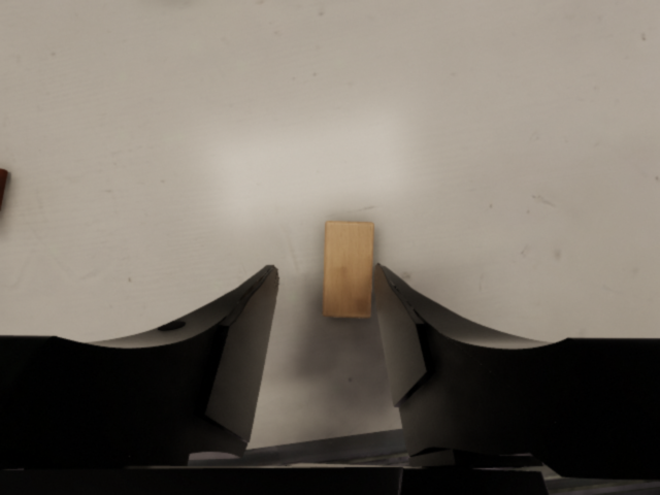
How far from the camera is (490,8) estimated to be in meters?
0.184

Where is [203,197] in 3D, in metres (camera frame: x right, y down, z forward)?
(-0.087, -0.034, 0.198)

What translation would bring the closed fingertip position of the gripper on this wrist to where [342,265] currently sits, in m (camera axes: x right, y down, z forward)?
(0.010, 0.004, 0.039)

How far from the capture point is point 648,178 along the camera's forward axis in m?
0.187

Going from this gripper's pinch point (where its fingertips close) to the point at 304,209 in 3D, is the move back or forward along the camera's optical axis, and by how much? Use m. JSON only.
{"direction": "forward", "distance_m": 0.055}

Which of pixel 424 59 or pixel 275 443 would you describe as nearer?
pixel 424 59

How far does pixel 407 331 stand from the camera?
0.290ft

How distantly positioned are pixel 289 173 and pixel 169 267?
10.7cm

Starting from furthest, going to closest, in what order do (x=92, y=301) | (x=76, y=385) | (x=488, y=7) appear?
(x=92, y=301), (x=488, y=7), (x=76, y=385)

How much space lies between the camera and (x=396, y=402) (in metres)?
0.109

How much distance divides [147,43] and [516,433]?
0.268 metres

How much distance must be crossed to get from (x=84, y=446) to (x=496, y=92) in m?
0.241

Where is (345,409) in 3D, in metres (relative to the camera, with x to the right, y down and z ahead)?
(0.011, 0.115, 0.204)

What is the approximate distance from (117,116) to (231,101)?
0.080 m

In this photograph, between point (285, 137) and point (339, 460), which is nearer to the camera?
point (285, 137)

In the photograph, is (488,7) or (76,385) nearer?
(76,385)

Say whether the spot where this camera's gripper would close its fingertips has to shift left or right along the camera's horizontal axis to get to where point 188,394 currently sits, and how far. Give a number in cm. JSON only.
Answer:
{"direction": "left", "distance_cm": 3.0}

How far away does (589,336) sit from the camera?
195 millimetres

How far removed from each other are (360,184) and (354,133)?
0.110ft

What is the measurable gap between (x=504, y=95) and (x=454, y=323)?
0.596ft

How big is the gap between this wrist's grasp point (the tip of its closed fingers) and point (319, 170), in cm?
8.0

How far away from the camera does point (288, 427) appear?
8.11 inches

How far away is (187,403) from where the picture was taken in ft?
0.207

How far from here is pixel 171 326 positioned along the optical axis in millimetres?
73

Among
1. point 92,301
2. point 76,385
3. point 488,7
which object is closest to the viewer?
point 76,385

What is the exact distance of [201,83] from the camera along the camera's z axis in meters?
0.193

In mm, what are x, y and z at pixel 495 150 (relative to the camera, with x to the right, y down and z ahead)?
(109, -64, 189)
